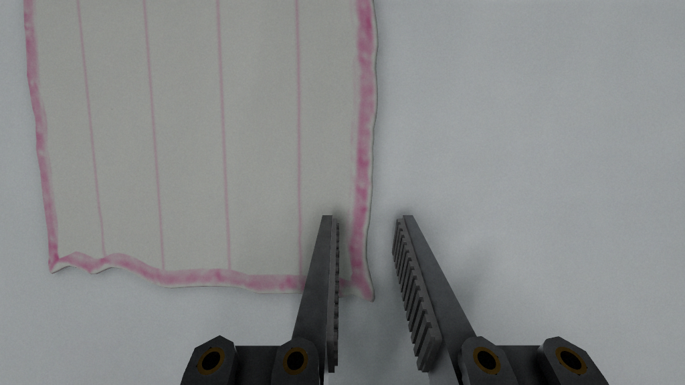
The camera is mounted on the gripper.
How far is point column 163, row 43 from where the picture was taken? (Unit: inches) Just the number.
5.5
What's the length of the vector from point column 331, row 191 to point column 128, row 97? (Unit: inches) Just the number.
5.3
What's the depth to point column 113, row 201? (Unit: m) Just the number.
0.157
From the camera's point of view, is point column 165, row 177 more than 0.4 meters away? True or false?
false
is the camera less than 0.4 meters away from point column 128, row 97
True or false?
true
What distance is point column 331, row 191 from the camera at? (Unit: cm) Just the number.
13.2
